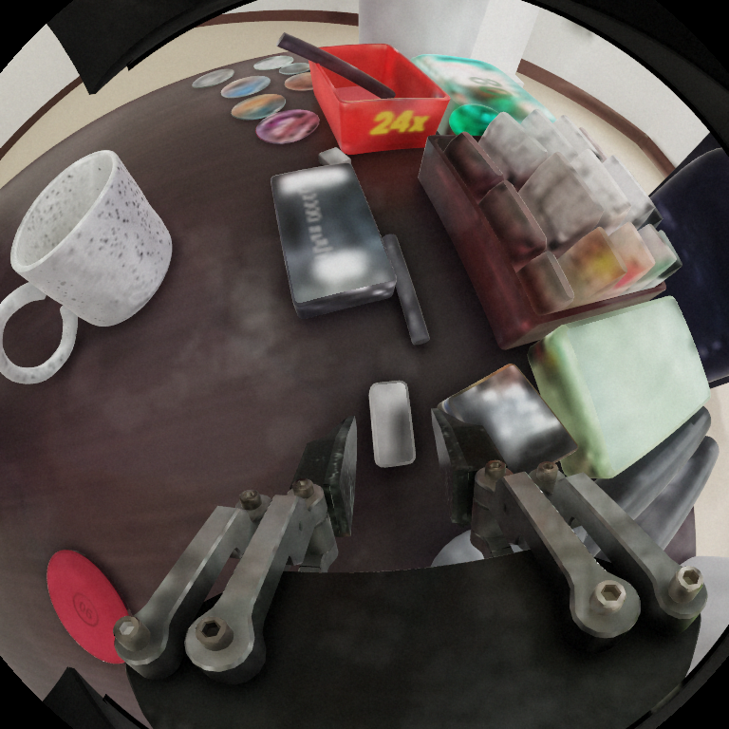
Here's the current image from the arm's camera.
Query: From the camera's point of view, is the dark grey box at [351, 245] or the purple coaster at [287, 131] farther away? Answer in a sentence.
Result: Ranking the purple coaster at [287, 131] and the dark grey box at [351, 245] by depth, the farther comes out as the purple coaster.
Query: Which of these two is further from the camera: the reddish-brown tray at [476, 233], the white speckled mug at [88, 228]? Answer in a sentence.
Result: Of the reddish-brown tray at [476, 233] and the white speckled mug at [88, 228], the one with the larger depth is the reddish-brown tray.
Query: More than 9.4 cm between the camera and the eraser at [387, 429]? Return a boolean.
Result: true
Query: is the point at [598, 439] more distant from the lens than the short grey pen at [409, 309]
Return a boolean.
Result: false
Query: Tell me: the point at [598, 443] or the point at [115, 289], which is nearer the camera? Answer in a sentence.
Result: Looking at the point at [598, 443] and the point at [115, 289], what sits nearer the lens is the point at [598, 443].
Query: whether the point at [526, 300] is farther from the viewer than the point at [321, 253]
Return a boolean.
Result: false
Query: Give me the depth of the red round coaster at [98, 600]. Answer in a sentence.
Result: The red round coaster at [98, 600] is at a depth of 11.6 cm.
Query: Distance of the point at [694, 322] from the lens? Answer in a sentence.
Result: The camera is separated from the point at [694, 322] by 31.7 cm.
